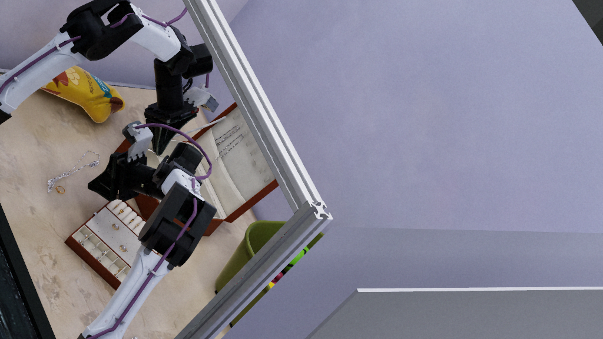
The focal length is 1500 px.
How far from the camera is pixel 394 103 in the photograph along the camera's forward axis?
3.23 metres

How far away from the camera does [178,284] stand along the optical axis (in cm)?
317.7

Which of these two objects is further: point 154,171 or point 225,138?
point 225,138

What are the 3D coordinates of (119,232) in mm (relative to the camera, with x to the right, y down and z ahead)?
(-380, 131, 3133)

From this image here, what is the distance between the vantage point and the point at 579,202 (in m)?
2.89

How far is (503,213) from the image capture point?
301.3 centimetres

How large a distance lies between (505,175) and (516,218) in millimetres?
92

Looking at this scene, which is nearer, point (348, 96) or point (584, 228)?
point (584, 228)

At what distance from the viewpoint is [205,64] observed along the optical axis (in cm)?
319.9

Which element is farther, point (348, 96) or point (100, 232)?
point (348, 96)

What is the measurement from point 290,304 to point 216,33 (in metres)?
0.38

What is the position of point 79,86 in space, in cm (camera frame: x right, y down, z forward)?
(-48.4, -18.0, 326.5)

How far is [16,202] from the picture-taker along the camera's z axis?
9.972 ft

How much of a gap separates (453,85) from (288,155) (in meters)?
1.24

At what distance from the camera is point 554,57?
2943 mm

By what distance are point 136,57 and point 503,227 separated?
104.5cm

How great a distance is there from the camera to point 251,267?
1.97m
